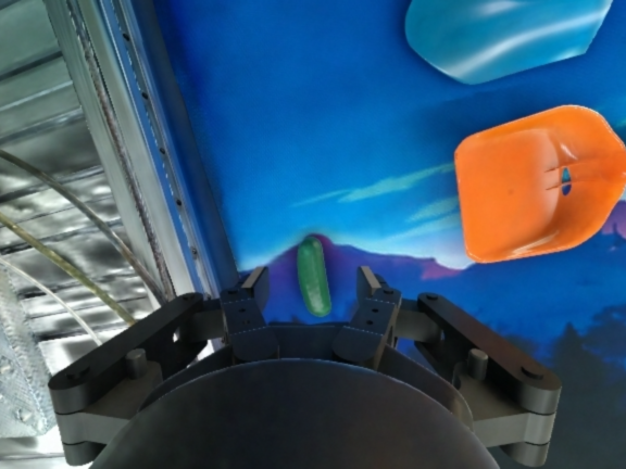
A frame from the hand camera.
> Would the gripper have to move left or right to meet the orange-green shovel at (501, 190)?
right
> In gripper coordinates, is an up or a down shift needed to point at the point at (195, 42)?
up
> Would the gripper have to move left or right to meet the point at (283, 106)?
left
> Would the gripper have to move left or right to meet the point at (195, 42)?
left
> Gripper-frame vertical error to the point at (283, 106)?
0.127 m up
